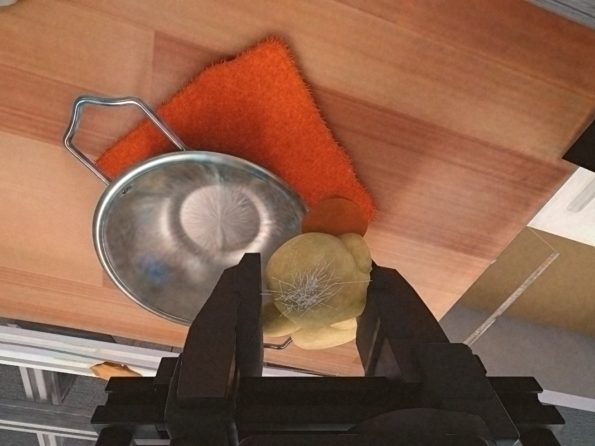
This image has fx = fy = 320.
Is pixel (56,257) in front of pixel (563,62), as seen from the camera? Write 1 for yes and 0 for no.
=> 0
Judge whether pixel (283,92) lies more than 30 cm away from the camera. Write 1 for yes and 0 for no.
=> 0
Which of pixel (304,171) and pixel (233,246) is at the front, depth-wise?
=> pixel (304,171)
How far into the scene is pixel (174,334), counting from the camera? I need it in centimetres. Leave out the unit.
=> 21.5
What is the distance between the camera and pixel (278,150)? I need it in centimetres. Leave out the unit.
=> 13.8
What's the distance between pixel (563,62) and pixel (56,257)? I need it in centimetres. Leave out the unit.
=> 26.0
